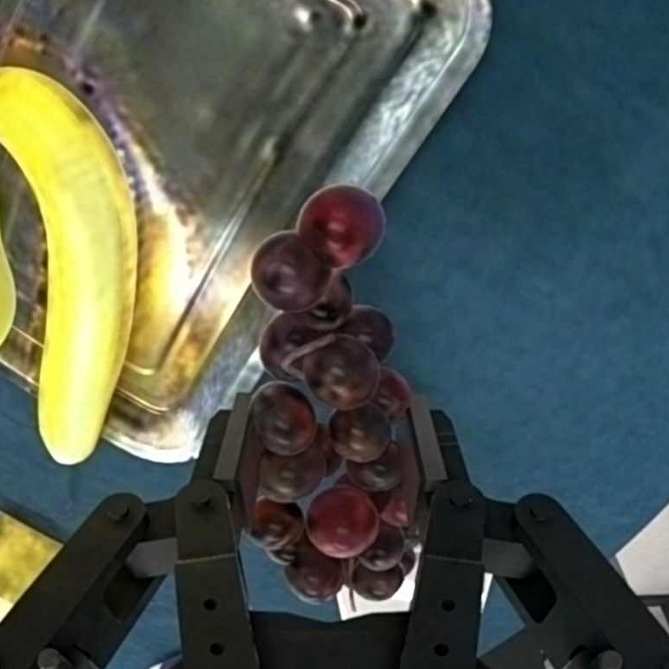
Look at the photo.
[INFO] depth at the spot at (43, 83): 0.133 m.
[INFO] the yellow banana at (94, 242) z distance from camera: 0.154 m.
[INFO] estimated depth of the spot at (79, 281): 0.158 m.
[INFO] distance between the spot at (79, 281) and the yellow banana at (94, 242): 0.016 m.
[INFO] the spot at (116, 135) depth estimate: 0.162 m.
[INFO] the spot at (99, 24) distance from viewpoint: 0.139 m.
